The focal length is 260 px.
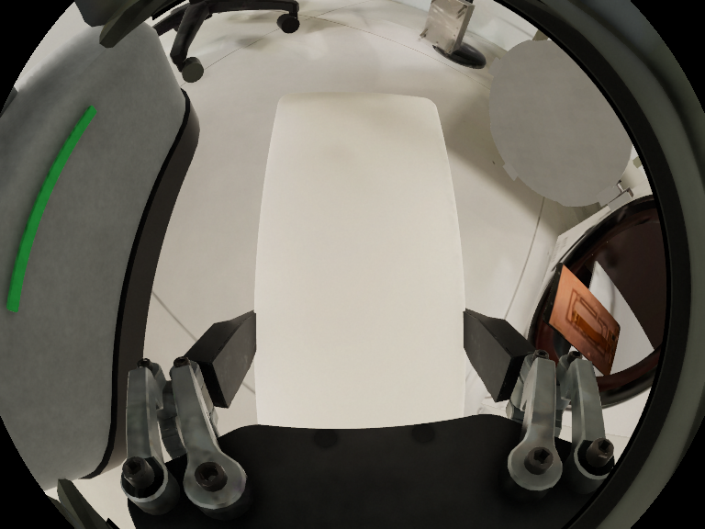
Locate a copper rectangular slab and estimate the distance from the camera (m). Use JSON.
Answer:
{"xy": [562, 313], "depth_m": 0.206}

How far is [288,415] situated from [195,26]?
2.398ft

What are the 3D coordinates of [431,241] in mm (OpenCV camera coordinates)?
(36, -10, 117)

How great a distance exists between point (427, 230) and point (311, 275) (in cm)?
5.6

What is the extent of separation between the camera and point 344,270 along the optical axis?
115 mm

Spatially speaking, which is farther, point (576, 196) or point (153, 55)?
point (576, 196)

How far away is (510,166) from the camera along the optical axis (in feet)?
1.084

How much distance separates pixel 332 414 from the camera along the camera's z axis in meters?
0.104

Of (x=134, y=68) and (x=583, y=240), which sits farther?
(x=583, y=240)

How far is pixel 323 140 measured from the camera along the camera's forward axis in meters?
0.126

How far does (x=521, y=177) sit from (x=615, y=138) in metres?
0.166

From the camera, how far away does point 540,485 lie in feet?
0.075

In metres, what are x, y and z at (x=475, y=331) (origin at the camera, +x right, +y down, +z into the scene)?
(0.050, 0.027, 0.098)

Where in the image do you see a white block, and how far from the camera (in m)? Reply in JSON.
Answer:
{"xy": [376, 325], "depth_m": 0.111}

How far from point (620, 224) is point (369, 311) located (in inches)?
13.40

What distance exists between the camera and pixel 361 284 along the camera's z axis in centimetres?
11.4

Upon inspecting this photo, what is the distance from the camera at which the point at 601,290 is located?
0.725ft

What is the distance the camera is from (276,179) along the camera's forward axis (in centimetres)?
12.2

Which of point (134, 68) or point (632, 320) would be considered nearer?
point (134, 68)
